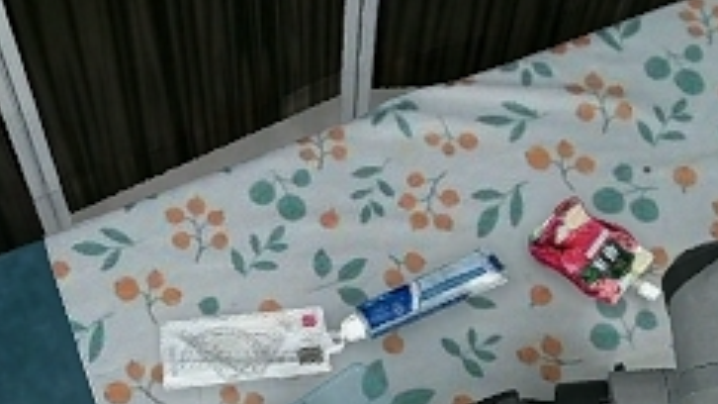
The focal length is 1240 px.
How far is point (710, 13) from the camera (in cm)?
148.5
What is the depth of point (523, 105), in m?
1.44
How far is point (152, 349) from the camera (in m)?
1.34
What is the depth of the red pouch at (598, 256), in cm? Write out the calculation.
Physical size ≈ 12.3 cm
Edge pixels: (546, 219), (640, 287)
Apparent size = √((640 − 546)² + (287 − 219)²) = 116 px
Depth = focal length × physical size / apparent size = 1240 × 12.3 / 116 = 131.5 cm
